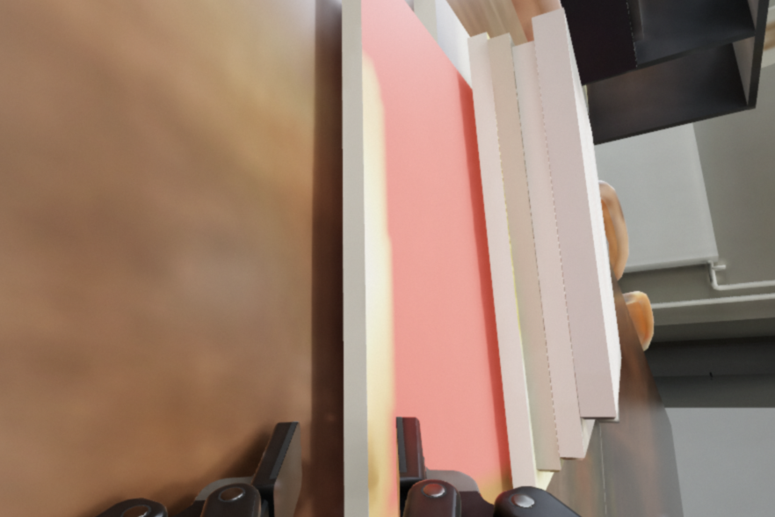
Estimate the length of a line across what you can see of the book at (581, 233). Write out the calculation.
Physical span ≈ 21.3 cm
Opposite edges: (554, 10), (604, 419)
Span in the image = √((604 - 554)² + (419 - 10)²) = 412 px
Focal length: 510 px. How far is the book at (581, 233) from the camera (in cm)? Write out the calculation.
Depth = focal length × physical span / span in the image = 510 × 21.3 / 412 = 26.4 cm
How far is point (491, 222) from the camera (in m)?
0.276
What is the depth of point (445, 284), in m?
0.236
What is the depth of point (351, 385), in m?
0.170
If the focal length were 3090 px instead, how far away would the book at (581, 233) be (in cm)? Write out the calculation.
Depth = focal length × physical span / span in the image = 3090 × 21.3 / 412 = 159.8 cm
